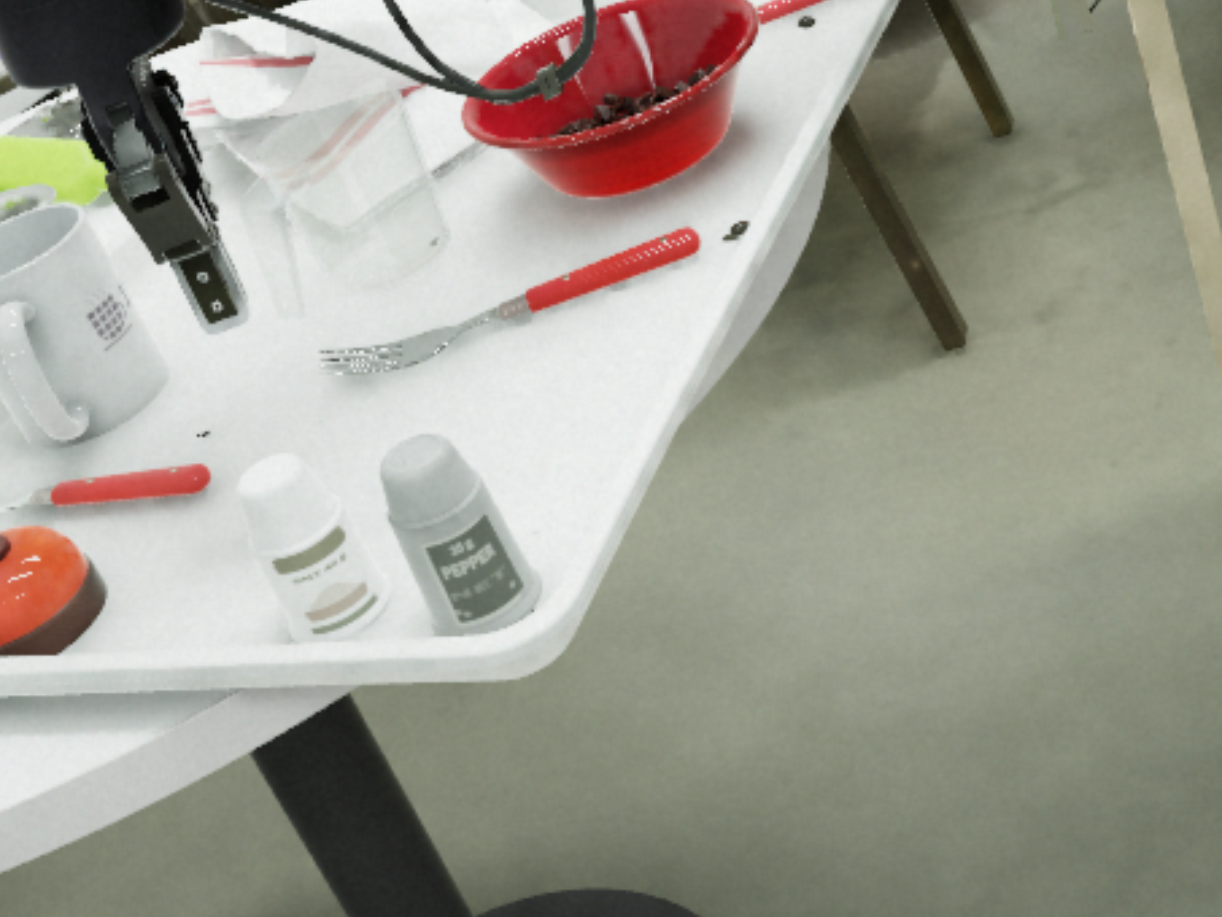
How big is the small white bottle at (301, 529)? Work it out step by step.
Actual size ≈ 7.6 cm
Opposite edges: (266, 458), (355, 636)
Size in the image = √((355 − 266)² + (636 − 458)²) = 199 px
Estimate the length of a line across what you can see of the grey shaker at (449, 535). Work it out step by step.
Actual size ≈ 3.9 cm
Opposite edges: (402, 554), (501, 515)
Size in the image = √((501 − 402)² + (554 − 515)²) = 106 px
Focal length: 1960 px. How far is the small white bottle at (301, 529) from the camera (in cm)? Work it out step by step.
Depth = focal length × actual size ÷ size in the image = 1960 × 7.6 ÷ 199 = 74.9 cm
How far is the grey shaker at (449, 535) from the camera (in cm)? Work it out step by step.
Depth = focal length × actual size ÷ size in the image = 1960 × 3.9 ÷ 106 = 72.1 cm
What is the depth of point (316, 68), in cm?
112.5
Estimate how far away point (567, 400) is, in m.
0.850
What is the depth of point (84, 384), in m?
0.970
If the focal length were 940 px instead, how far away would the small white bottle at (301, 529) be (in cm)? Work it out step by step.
Depth = focal length × actual size ÷ size in the image = 940 × 7.6 ÷ 199 = 35.9 cm
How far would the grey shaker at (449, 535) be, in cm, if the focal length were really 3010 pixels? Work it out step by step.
Depth = focal length × actual size ÷ size in the image = 3010 × 3.9 ÷ 106 = 110.7 cm
